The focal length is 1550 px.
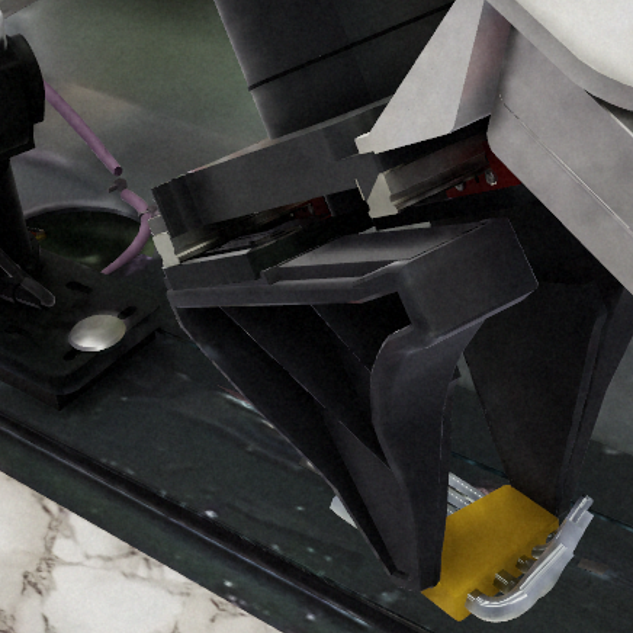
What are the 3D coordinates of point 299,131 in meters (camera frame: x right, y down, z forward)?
(-0.003, -0.032, 0.269)

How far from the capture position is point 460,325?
0.777ft

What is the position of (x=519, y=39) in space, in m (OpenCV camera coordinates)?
(0.025, -0.035, 0.199)

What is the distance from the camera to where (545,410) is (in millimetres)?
330

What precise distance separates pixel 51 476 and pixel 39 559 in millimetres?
69

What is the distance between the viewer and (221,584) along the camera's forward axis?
2.039ft

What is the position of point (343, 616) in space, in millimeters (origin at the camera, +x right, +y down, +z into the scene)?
(11, 117, 601)

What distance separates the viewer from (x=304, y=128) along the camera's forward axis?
273 mm

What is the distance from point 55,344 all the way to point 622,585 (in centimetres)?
27.7

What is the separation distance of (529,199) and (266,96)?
0.059 m

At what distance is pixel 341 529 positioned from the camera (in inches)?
24.46

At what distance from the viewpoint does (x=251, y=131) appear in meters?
0.885

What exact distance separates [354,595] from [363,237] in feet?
1.128

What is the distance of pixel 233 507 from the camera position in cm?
63.8

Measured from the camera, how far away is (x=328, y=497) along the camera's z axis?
63.7 cm

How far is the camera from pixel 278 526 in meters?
0.626
